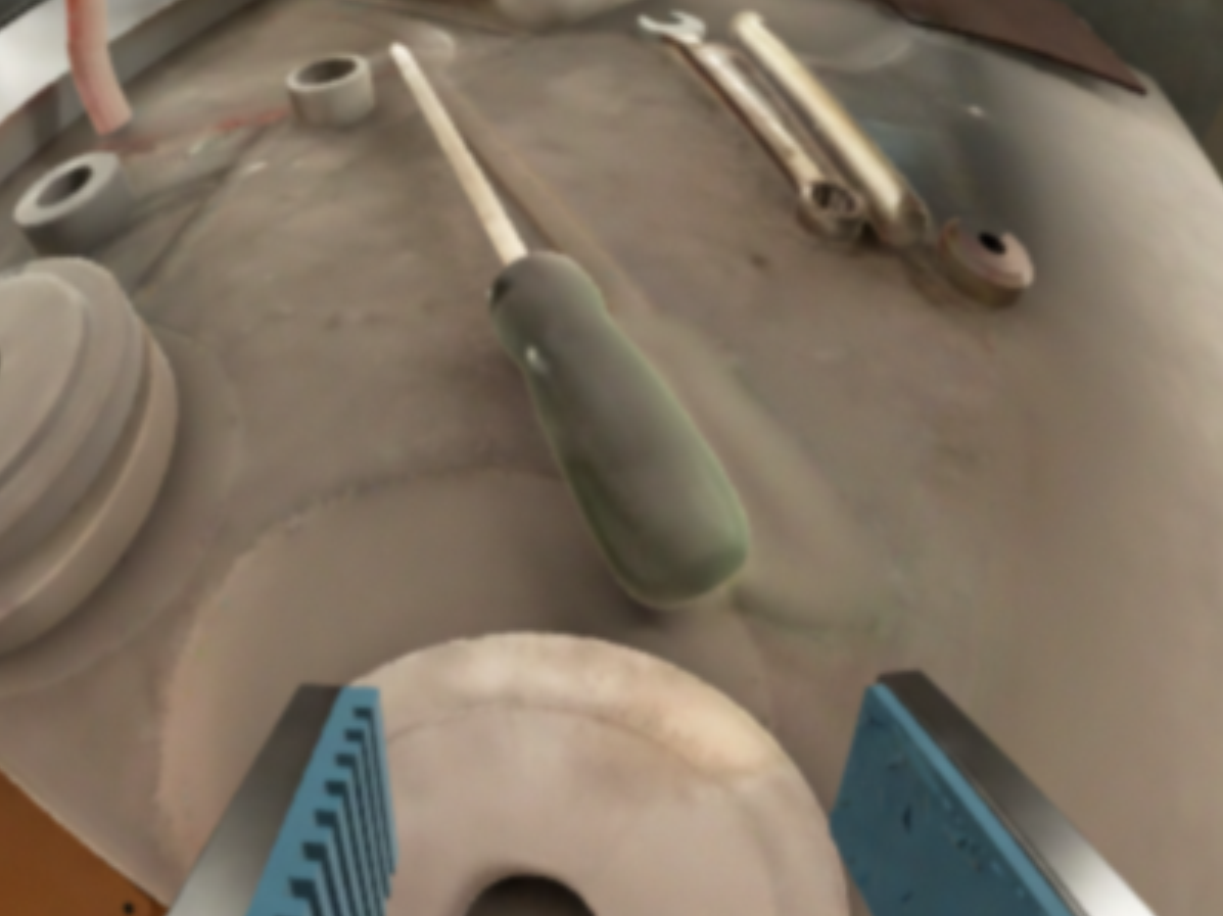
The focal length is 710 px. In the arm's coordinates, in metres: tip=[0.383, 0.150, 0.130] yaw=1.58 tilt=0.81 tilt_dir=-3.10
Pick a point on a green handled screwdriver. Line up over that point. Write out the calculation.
Green handled screwdriver: pixel (648, 494)
Where the gripper would land: (599, 808)
Gap right in the image ≈ 0.009 m
Gap up in the image ≈ 0.048 m
Image right, in the arm's axes = (cos(yaw), sin(yaw)) = (cos(1.58), sin(1.58)) = (-0.009, 1.000)
Image up, in the arm's axes = (-sin(yaw), cos(yaw)) = (-1.000, -0.009)
Move = gap right × image right + gap up × image up = 0.009 × (-0.009, 1.000) + 0.048 × (-1.000, -0.009) = (-0.048, 0.009) m
New position = tip + move = (0.383, 0.150) + (-0.048, 0.009) = (0.335, 0.159) m
Distance to move = √((-0.048)² + 0.009²) = 0.049 m
Already lined up (within 0.02 m)? 0.049 ≥ 0.02, so no
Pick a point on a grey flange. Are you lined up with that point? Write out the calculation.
Grey flange: pixel (41, 329)
Where the gripper would land: (599, 808)
Gap right in the image ≈ -0.126 m
Gap up in the image ≈ 0.095 m
Image right, in the arm's axes = (cos(yaw), sin(yaw)) = (cos(1.58), sin(1.58)) = (-0.009, 1.000)
Image up, in the arm's axes = (-sin(yaw), cos(yaw)) = (-1.000, -0.009)
Move = gap right × image right + gap up × image up = -0.126 × (-0.009, 1.000) + 0.095 × (-1.000, -0.009) = (-0.094, -0.127) m
New position = tip + move = (0.383, 0.150) + (-0.094, -0.127) = (0.289, 0.023) m
Distance to move = √((-0.094)² + (-0.127)²) = 0.158 m
Lined up (within 0.02 m)? 0.158 ≥ 0.02, so no
